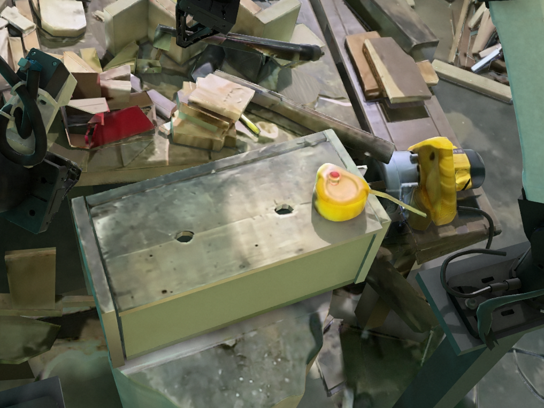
| distance the brown board near column 400, row 83 to the wooden block near column 198, row 132 (mm) | 679 |
| distance the red cardboard box near column 131, row 119 to the weathered wooden box near column 142, row 277 (mm) | 306 |
| distance the point at column 210, row 145 to the point at column 460, row 179 (mm) | 556 |
| distance the point at column 375, row 253 to the point at column 307, row 160 (mm) | 139 |
| distance the point at column 51, row 118 to the point at column 34, row 402 (mm) | 246 |
